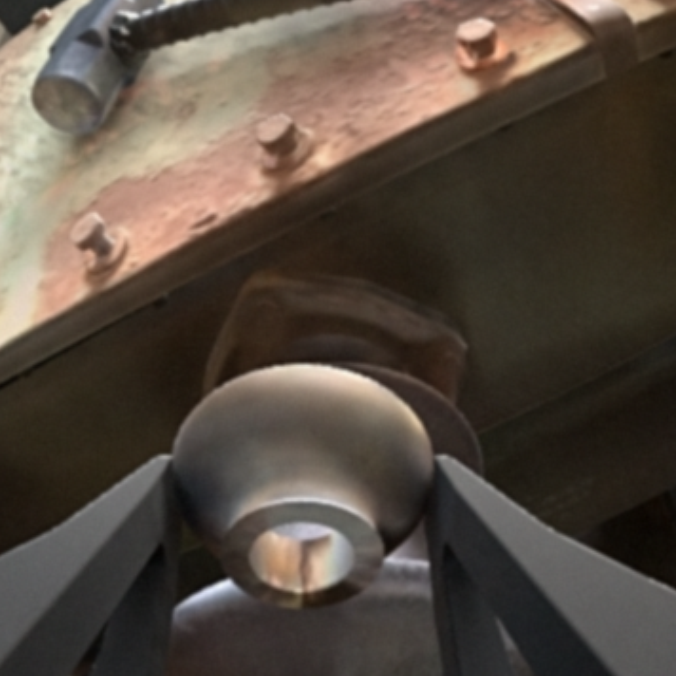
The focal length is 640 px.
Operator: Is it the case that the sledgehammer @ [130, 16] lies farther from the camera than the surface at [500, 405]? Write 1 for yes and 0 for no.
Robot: 0
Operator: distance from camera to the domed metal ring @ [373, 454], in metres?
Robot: Maybe 0.091 metres.
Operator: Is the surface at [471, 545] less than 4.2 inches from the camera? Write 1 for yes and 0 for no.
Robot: 1
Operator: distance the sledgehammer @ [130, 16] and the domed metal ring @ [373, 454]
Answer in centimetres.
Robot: Around 33.7 centimetres, point to point.
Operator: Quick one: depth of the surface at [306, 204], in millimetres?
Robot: Maybe 260 millimetres.
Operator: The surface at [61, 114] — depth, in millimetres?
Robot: 323 millimetres.
